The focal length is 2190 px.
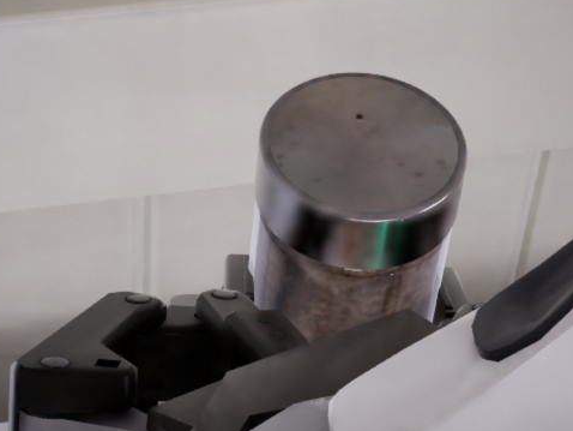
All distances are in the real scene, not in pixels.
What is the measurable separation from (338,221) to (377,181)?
0.013 m

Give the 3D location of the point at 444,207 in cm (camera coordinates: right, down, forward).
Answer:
(3.3, -0.2, 46.4)

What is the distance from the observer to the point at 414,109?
479 millimetres

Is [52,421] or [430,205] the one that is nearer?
[52,421]

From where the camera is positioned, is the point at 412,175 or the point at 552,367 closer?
the point at 552,367

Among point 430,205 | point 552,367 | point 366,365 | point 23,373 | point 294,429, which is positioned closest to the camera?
point 552,367

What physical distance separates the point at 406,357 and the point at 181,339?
14.4cm

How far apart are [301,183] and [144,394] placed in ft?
0.182

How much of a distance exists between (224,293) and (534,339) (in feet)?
0.568

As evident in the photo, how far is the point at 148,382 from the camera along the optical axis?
46.3cm

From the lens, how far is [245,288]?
0.485 meters

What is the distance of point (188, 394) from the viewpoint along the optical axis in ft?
1.382

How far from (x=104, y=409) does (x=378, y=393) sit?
0.372 ft

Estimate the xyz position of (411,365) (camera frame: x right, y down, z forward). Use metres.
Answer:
(0.018, 0.022, 0.320)

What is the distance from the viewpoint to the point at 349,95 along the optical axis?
481 millimetres

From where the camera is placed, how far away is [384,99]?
1.577 ft

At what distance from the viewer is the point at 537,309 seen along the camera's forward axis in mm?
314

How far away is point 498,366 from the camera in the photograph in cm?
30.3

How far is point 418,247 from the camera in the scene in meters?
0.468

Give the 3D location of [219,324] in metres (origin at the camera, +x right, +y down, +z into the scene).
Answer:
(-0.014, 0.023, 0.453)

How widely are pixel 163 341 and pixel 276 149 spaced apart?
0.047 metres

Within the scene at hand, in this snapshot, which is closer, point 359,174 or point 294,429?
point 294,429

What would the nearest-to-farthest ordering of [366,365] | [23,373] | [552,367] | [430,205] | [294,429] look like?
[552,367] → [294,429] → [366,365] → [23,373] → [430,205]
